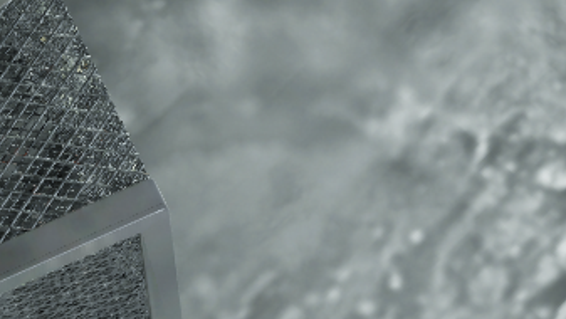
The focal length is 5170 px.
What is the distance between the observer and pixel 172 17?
1.05 meters

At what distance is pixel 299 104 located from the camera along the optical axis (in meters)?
1.04

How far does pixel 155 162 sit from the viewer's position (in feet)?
3.41

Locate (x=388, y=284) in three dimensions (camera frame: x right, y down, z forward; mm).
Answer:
(21, 25, 1029)

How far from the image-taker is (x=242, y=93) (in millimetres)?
1045

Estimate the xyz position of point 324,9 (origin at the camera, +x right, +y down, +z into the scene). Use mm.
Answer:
(9, -31, 1051)

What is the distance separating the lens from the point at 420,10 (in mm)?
1050

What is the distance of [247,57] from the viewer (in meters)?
1.05

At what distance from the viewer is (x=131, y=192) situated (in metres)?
0.92

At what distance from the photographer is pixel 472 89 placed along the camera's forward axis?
1.04m

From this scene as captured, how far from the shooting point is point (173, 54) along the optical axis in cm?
104.8
